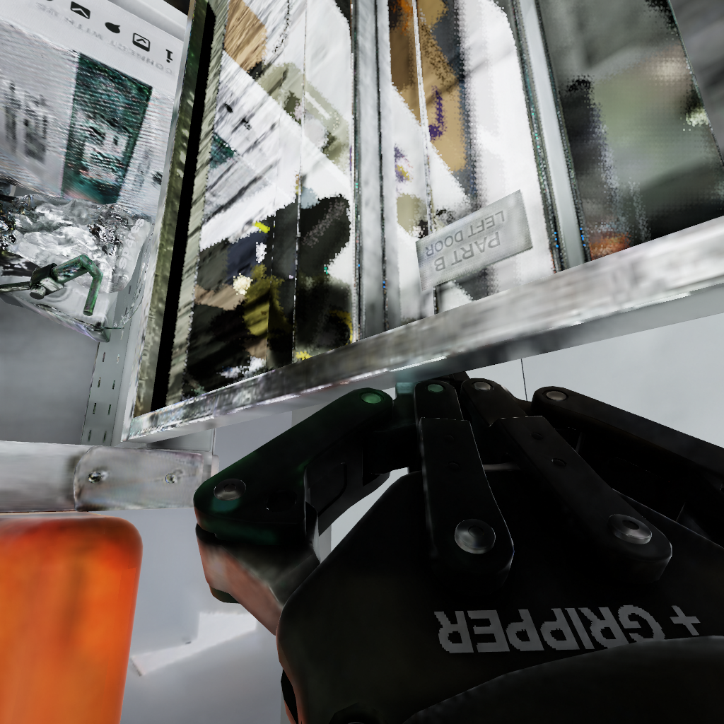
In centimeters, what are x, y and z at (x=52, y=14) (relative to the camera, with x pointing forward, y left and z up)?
(33.9, 24.7, 27.8)

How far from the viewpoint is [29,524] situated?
0.563 ft

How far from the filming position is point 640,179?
9.7cm

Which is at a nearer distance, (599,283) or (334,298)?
(599,283)

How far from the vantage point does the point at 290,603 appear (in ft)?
0.21

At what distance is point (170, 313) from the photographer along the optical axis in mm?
282

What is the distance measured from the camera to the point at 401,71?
165mm

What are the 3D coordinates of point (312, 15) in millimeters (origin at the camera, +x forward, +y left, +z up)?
(203, 24, 165)

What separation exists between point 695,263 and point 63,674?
0.23 m

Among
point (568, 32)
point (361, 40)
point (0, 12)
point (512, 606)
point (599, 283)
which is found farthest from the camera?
point (0, 12)

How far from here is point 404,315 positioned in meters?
0.14

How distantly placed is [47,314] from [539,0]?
595mm

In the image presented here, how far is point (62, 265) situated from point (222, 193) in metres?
0.27

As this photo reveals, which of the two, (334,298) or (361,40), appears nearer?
(334,298)

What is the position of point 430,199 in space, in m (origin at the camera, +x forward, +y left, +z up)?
(0.124, -0.020, 0.048)

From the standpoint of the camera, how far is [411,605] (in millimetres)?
64

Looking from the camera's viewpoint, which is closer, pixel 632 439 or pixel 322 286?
pixel 632 439

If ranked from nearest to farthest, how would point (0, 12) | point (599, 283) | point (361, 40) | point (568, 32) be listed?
1. point (599, 283)
2. point (568, 32)
3. point (361, 40)
4. point (0, 12)

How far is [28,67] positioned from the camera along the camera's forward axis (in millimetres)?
352

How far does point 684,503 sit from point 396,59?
0.18 metres

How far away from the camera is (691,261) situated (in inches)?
2.96

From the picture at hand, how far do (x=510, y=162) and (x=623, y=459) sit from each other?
0.08m

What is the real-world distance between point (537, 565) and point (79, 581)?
0.17 meters
